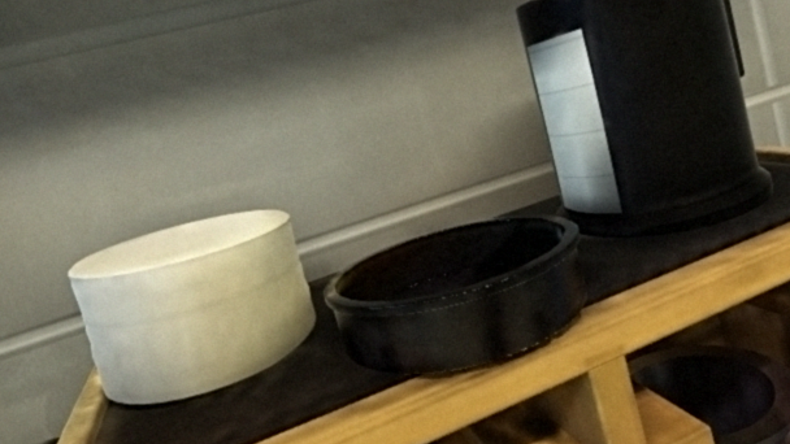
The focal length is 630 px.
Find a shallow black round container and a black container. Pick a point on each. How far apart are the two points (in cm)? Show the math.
Shallow black round container: pixel (420, 310), depth: about 14.4 cm
Black container: pixel (610, 59), depth: about 19.8 cm
Difference in the image plane: about 8.8 cm
Depth difference = 19.8 - 14.4 = 5.4 cm
Straight-line distance = sqrt(difference in the image plane^2 + depth difference^2) = sqrt(8.8^2 + 5.4^2) = 10.3 cm
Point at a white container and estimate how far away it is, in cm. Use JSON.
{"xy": [147, 336], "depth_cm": 16.5}
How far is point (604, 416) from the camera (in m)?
0.155
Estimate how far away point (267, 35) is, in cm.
26.4
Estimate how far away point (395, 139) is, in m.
0.282
